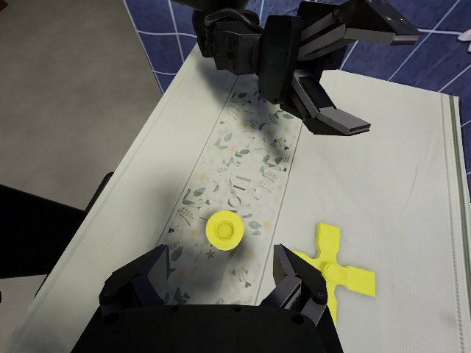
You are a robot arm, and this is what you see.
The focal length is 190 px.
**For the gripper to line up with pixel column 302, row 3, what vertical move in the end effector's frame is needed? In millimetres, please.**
220 millimeters up

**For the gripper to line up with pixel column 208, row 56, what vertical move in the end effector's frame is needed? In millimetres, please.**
245 millimeters up

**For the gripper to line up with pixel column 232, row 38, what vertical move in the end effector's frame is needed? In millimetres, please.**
216 millimeters up

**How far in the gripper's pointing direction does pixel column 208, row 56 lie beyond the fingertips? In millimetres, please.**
Approximately 205 millimeters

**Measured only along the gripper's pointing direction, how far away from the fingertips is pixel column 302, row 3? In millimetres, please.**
Approximately 43 millimeters

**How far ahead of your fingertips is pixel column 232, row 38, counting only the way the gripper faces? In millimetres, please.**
Approximately 93 millimeters

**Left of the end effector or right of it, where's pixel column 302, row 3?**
Right

